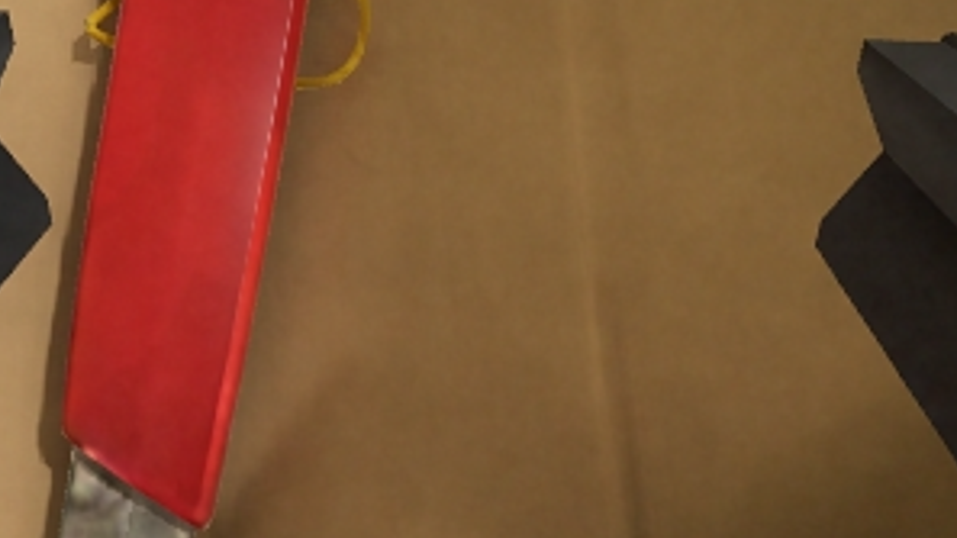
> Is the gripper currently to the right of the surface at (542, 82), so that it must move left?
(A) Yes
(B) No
B
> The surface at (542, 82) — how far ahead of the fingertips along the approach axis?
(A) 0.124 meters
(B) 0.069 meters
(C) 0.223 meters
B
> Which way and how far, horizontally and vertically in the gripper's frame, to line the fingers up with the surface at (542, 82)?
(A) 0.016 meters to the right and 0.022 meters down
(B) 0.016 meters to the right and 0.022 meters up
A
